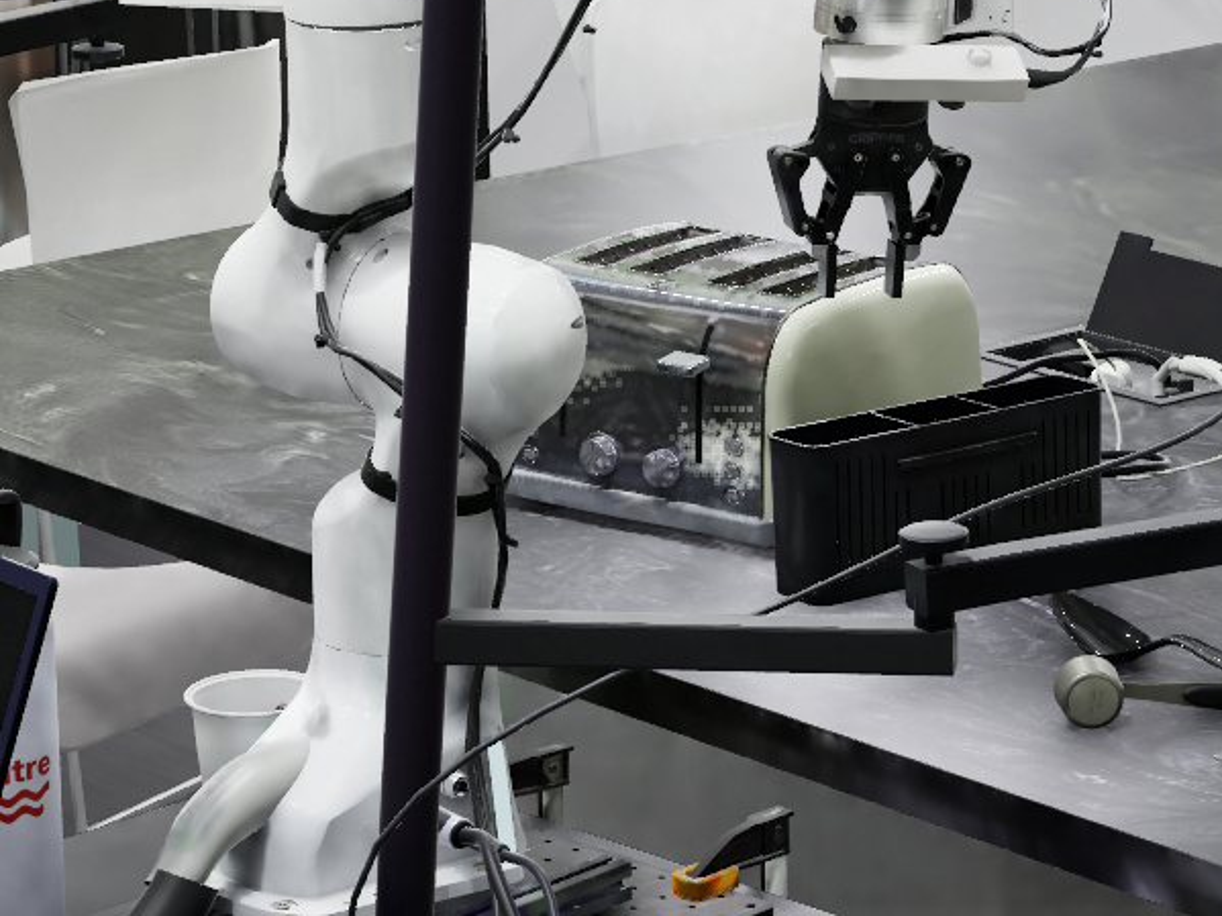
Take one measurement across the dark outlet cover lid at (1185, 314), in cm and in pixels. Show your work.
True span ≈ 7.6 cm
Edge pixels: (1176, 352), (1200, 261)
Apparent span = √((1200 − 1176)² + (352 − 261)²) = 94 px
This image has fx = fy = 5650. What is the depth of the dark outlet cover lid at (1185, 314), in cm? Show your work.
Depth = focal length × true span ÷ apparent span = 5650 × 7.6 ÷ 94 = 456.8 cm
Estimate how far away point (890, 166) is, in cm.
379.4
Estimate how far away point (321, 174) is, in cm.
332.6
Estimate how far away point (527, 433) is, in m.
3.354
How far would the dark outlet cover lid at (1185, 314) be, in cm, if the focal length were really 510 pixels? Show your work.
Depth = focal length × true span ÷ apparent span = 510 × 7.6 ÷ 94 = 41.2 cm
